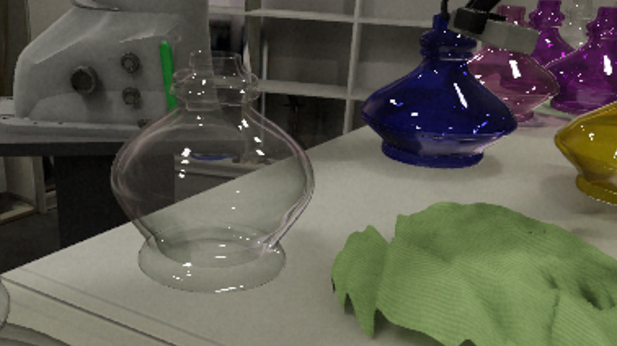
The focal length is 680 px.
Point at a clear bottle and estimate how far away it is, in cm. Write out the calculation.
Position in the image: (226, 216)
Opposite edges: (161, 114), (268, 282)
Apparent span = √((268 − 161)² + (282 − 114)²) = 199 px
True span ≈ 11.1 cm
Distance from the camera = focal length × true span / apparent span = 680 × 11.1 / 199 = 37.9 cm
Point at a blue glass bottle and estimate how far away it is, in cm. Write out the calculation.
Position in the image: (428, 131)
Opposite edges: (404, 76), (489, 145)
Apparent span = √((489 − 404)² + (145 − 76)²) = 109 px
True span ≈ 10.2 cm
Distance from the camera = focal length × true span / apparent span = 680 × 10.2 / 109 = 63.6 cm
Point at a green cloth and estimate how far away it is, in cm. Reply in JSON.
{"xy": [466, 294], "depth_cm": 33.3}
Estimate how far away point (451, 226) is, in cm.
40.0
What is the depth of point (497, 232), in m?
0.383
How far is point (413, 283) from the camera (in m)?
0.347
